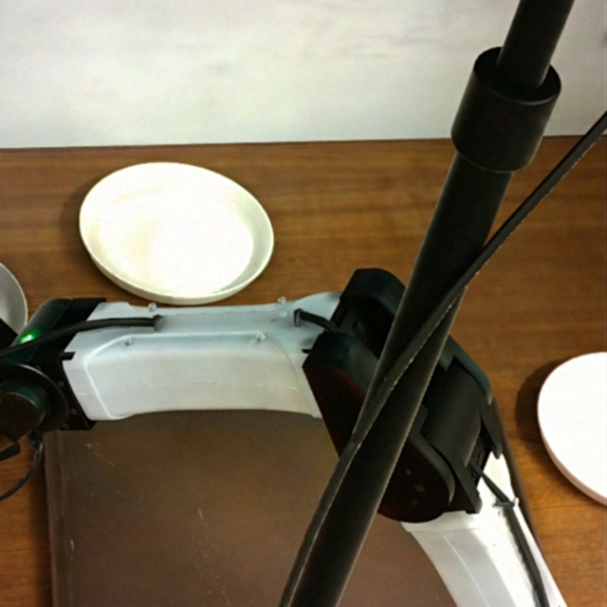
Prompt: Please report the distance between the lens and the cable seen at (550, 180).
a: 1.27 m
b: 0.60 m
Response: b

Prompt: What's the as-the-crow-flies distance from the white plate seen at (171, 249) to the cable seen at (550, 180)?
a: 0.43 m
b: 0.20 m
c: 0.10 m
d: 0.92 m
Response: d

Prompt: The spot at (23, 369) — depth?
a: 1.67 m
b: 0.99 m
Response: b

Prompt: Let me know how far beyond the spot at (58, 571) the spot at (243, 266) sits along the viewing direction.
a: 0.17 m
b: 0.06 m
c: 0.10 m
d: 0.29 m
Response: d

